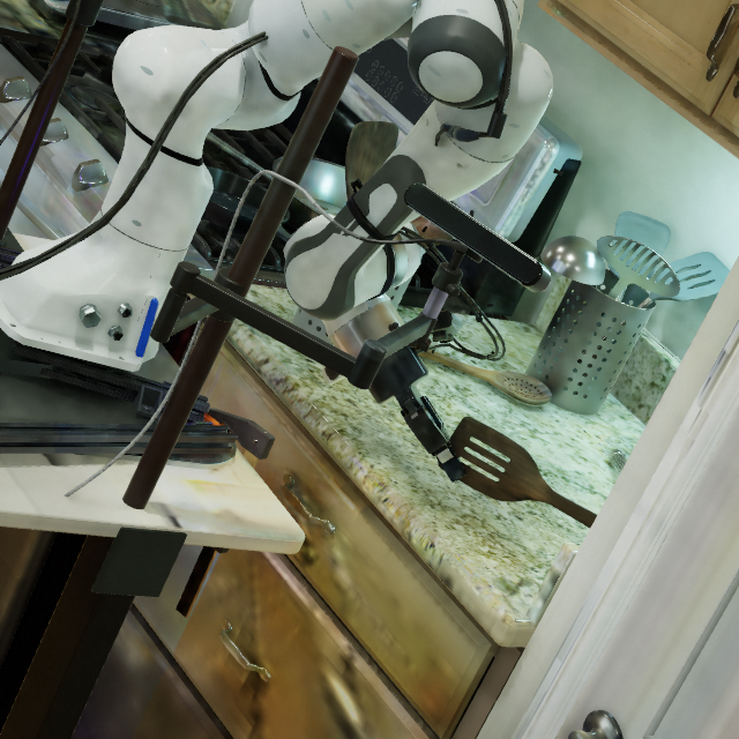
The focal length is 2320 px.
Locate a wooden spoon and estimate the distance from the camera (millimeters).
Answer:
[539, 392], 3203 millimeters

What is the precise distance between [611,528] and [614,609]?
0.290ft

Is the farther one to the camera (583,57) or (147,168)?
(583,57)

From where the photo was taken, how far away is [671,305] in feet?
10.876

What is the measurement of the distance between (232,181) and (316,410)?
0.570 metres

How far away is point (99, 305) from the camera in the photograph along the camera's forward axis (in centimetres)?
263.4

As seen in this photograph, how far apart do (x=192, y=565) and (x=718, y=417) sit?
35.76 inches

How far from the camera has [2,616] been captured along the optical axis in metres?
3.258

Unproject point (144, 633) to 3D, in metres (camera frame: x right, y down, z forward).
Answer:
(-0.304, 0.357, 3.132)

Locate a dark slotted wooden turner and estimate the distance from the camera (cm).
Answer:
(520, 479), 280.1 cm

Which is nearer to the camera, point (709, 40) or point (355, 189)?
point (355, 189)

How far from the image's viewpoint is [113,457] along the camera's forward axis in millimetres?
2563

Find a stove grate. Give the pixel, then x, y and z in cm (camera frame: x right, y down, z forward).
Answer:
(113, 118), at (-38.0, -37.3, 343.7)

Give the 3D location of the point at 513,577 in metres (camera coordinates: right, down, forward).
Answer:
(0.166, 0.241, 2.676)

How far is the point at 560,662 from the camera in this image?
8.333 ft

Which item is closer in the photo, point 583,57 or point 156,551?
point 156,551

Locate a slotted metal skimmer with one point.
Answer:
(610, 259)

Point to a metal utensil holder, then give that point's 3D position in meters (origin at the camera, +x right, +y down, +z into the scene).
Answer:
(594, 401), at (0.313, 0.044, 3.223)

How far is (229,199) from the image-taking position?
10.858 ft

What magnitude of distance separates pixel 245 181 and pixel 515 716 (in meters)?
1.037

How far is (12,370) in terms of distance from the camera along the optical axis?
262.3 centimetres

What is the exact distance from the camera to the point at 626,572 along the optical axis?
2482 millimetres
